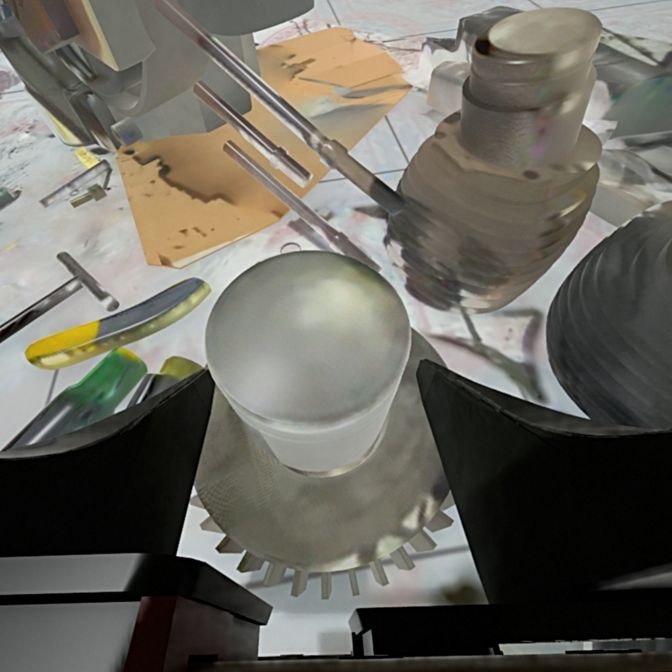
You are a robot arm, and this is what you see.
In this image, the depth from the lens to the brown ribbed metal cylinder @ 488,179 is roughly 20.4 centimetres.
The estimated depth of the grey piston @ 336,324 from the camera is 9.7 centimetres.
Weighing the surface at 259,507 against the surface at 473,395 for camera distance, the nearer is the surface at 473,395.
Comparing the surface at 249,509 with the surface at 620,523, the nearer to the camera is the surface at 620,523.
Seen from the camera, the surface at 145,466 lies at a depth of 9.5 centimetres.
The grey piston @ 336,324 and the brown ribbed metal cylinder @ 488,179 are 16.3 centimetres apart.
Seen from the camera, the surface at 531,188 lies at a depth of 19.9 centimetres.
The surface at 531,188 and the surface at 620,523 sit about 18.9 centimetres from each other.
